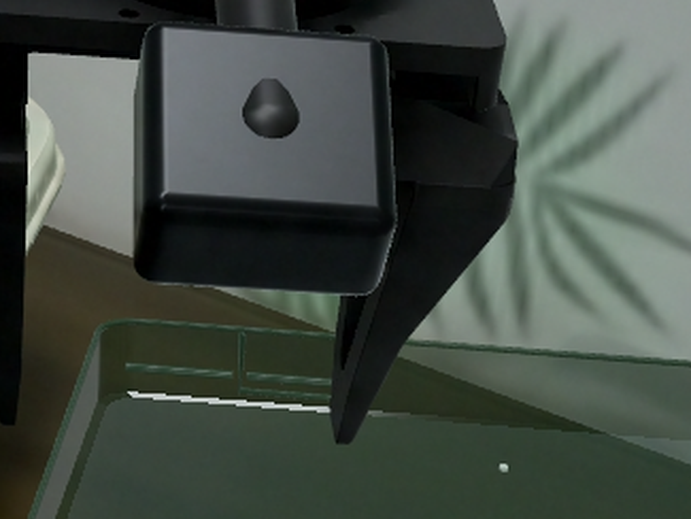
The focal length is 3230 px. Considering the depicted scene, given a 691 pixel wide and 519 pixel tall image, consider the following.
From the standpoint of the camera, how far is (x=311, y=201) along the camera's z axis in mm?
526

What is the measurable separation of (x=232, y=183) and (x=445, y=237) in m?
0.100

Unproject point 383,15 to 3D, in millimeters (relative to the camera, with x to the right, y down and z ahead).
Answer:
(7, -46, 607)

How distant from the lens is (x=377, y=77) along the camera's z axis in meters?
0.543

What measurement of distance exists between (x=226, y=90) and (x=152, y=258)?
0.101 feet

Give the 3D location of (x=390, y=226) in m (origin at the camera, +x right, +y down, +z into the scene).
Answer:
(0.007, -0.005, 0.528)

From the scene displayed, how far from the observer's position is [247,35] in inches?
21.42

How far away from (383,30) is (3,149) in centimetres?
7.4

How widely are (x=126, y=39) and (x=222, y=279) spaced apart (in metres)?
0.073

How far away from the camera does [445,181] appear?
1.998 ft

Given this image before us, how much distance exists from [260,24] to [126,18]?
0.047 metres

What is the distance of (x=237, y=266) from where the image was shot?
0.533 meters

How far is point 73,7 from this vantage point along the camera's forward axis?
0.592 m

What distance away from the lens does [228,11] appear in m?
0.558

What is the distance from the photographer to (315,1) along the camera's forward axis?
23.63 inches

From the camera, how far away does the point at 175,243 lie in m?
0.527

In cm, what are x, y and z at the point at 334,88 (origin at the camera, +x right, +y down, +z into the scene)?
(-0.2, -2.9, 54.0)
